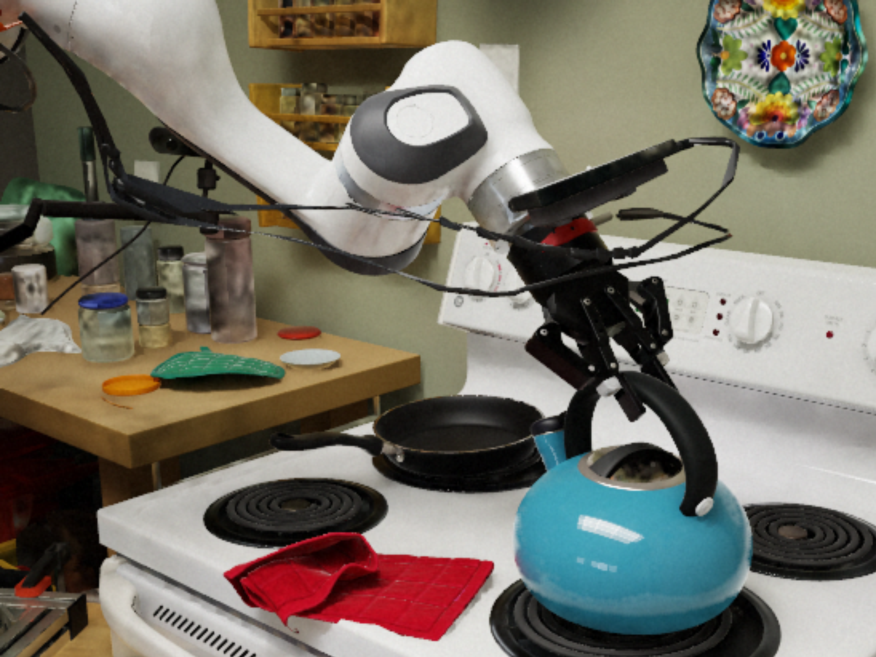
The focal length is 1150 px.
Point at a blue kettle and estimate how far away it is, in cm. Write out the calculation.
Position in the image: (648, 534)
Opposite edges: (568, 406), (673, 631)
Apparent span = sqrt((673 - 568)^2 + (631 - 406)^2) = 248 px
Actual span ≈ 21.2 cm
Depth = focal length * actual span / apparent span = 1150 * 21.2 / 248 = 98.3 cm
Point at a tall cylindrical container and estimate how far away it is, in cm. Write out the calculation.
Position in the image: (237, 258)
Opposite edges: (226, 216), (234, 343)
Apparent span = sqrt((234 - 226)^2 + (343 - 216)^2) = 127 px
Actual span ≈ 21.2 cm
Depth = focal length * actual span / apparent span = 1150 * 21.2 / 127 = 192.0 cm
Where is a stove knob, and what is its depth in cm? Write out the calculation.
Position in the image: (758, 326)
Opposite edges: (752, 297), (752, 343)
Apparent span = 343 - 297 = 46 px
Actual span ≈ 5.1 cm
Depth = focal length * actual span / apparent span = 1150 * 5.1 / 46 = 127.5 cm
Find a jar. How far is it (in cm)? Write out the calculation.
Position in the image: (149, 304)
Opposite edges: (150, 286), (156, 348)
Apparent span = sqrt((156 - 150)^2 + (348 - 286)^2) = 62 px
Actual span ≈ 10.2 cm
Depth = focal length * actual span / apparent span = 1150 * 10.2 / 62 = 189.2 cm
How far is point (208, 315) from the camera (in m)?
1.992
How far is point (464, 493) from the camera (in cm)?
129.0
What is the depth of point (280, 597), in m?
0.994
